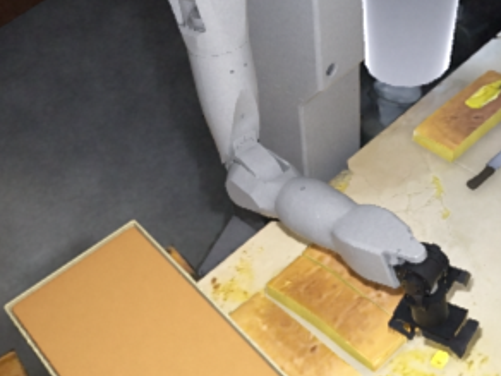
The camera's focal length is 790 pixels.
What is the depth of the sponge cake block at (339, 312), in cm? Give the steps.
True size ≈ 26.7 cm
Opposite edges: (283, 271), (394, 353)
Size in the image = √((394 - 283)² + (353 - 271)²) = 138 px
Depth = focal length × true size / size in the image = 790 × 26.7 / 138 = 152.8 cm
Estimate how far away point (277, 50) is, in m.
1.55
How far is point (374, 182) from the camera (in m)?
1.72
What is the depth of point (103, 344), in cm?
125.6
